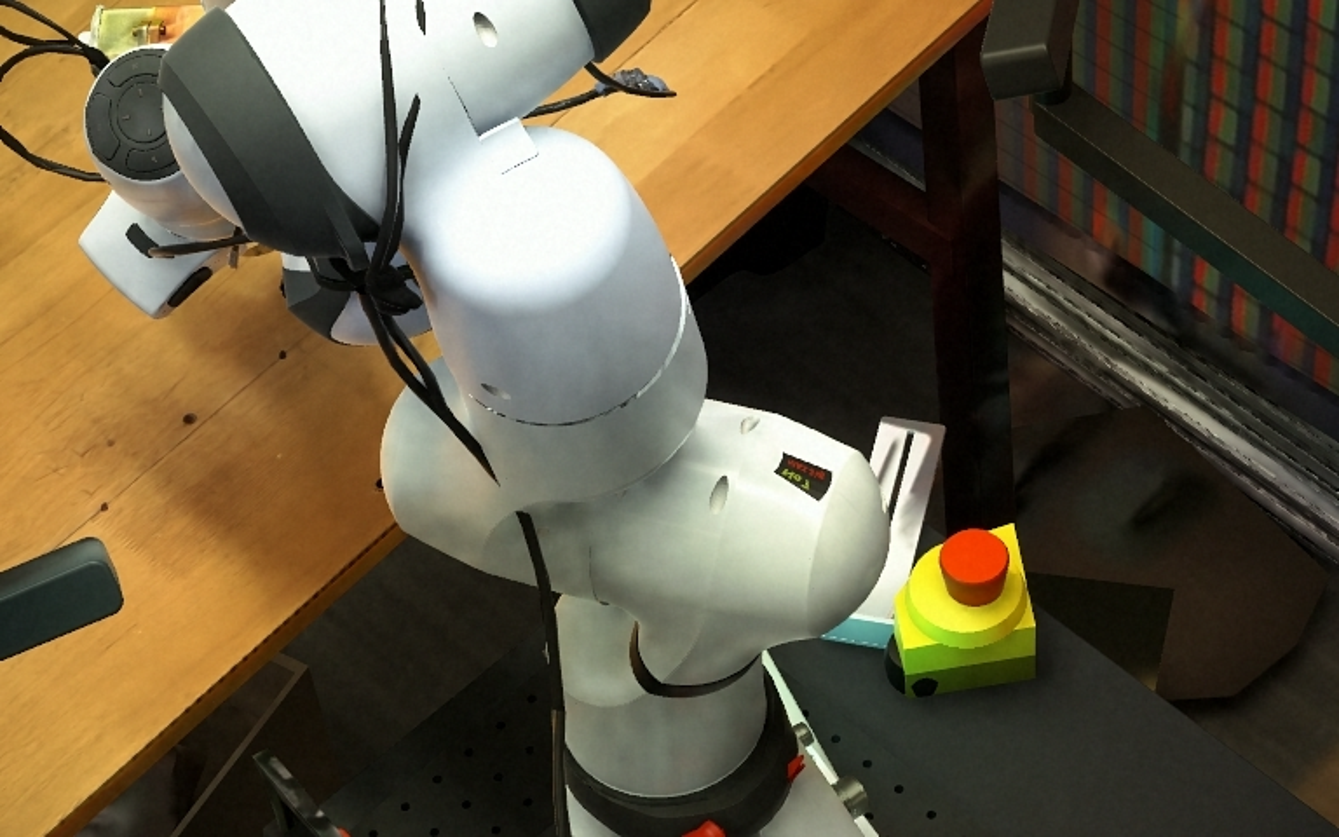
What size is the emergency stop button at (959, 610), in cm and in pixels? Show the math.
Physical size ≈ 8.0 cm
Edge pixels: (894, 621), (1030, 599)
Apparent size = √((1030 - 894)² + (621 - 599)²) = 138 px
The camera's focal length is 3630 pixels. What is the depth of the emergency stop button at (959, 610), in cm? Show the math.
Distance = focal length · physical size / apparent size = 3630 · 8.0 / 138 = 210.4 cm
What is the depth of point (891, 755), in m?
2.108
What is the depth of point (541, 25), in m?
1.496
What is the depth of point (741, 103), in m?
2.287
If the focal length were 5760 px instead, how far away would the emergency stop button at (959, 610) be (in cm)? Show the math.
Distance = focal length · physical size / apparent size = 5760 · 8.0 / 138 = 333.9 cm
